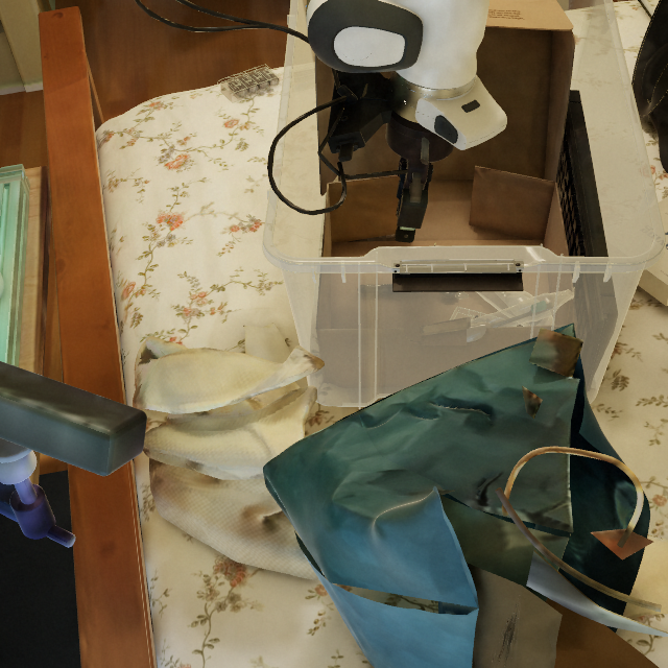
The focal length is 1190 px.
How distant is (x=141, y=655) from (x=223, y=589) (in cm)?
19.8

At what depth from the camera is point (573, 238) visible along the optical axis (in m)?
1.383

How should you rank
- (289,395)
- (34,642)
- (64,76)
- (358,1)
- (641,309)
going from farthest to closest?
(34,642) > (64,76) > (641,309) > (289,395) > (358,1)

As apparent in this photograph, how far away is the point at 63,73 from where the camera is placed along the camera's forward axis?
5.402 ft

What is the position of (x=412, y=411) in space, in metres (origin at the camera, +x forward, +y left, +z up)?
(1.021, -0.068, -0.067)

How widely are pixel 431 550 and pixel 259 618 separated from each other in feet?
1.203

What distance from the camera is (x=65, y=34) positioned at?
5.629 feet

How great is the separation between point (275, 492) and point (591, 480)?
0.957 ft

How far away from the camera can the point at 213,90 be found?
1800 mm

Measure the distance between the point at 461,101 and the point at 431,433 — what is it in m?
0.387

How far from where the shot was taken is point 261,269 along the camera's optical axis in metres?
1.514

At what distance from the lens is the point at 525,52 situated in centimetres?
151.0

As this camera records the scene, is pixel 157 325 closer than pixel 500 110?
No

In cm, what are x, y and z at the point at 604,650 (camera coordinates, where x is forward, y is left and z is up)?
(97.1, -22.1, -25.9)

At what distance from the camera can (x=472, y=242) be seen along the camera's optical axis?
1521mm

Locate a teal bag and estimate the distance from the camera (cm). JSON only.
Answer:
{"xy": [555, 526], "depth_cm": 95.1}

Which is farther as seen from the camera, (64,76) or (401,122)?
(64,76)

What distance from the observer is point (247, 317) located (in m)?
1.437
